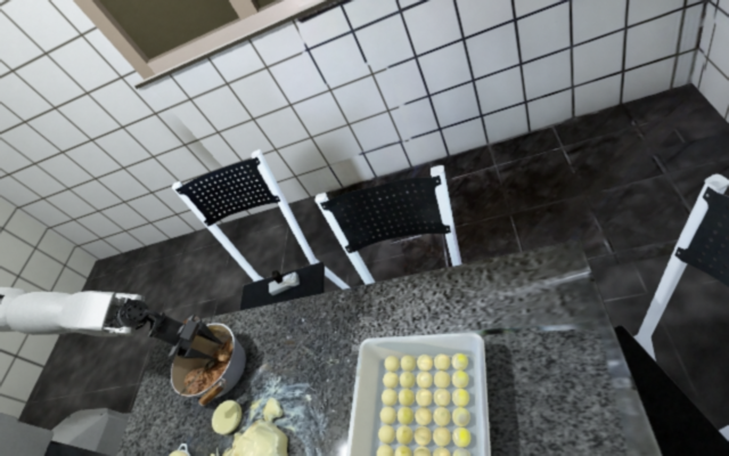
**Question:** Give the 3D distance separating the white tray @ (360, 437) and the yellow dough round @ (228, 418). Measure in metres. No need to be exact. Digits only.
**Answer:** 0.4

**Question:** Camera-wise, the white tray @ (360, 437) or the yellow dough round @ (228, 418), which is closer?
**Answer:** white tray

**Question:** How far back from the lens is the chair @ (261, 295)? Measure in metres. No need to be exact. Digits only.
**Answer:** 1.7

**Question:** The point at (338, 97) is how far from the camera? Measure in metres. No need to be exact. Digits only.
**Answer:** 2.0

**Question:** farther from camera: the point at (427, 135) or the point at (213, 7)?
**Answer:** point at (427, 135)

**Question:** distance from camera to the point at (288, 130)? Measure in metres. No need to be exact. Digits only.
**Answer:** 2.2

**Question:** If you stretched a string from the chair @ (261, 295) straight to the point at (427, 135), how long would it be? Measure in metres. No need to be exact. Digits only.
**Answer:** 1.2

